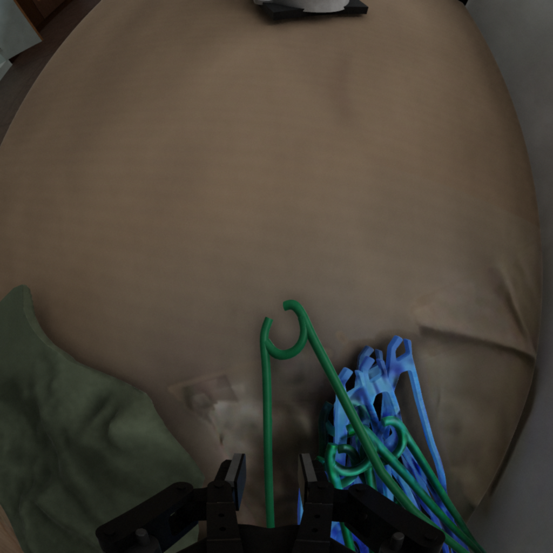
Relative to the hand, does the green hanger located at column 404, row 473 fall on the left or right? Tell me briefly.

Right!

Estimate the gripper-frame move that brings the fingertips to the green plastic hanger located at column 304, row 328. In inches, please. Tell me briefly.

Head 0.9 in to the right, 3.6 in up and 1.7 in forward.

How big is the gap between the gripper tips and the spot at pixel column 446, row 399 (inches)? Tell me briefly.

7.8 in away.

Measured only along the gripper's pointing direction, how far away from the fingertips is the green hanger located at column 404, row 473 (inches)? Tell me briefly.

Close to 1.2 in.

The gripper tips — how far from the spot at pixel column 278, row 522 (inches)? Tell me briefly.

It measures 6.3 in.

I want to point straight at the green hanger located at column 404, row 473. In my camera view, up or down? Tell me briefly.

Move the hand down.

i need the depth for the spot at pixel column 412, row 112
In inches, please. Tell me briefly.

Around 10.9 in.

